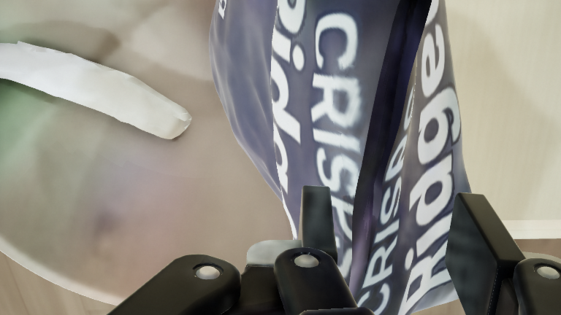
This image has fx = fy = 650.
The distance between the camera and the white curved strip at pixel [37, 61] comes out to 40.4 cm.
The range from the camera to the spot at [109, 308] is 164.7 cm.
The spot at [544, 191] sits 51.1 cm from the camera.
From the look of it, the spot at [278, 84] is 21.8 cm from the camera.
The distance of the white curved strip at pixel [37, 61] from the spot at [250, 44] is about 16.6 cm.
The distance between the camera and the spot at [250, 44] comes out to 31.0 cm.
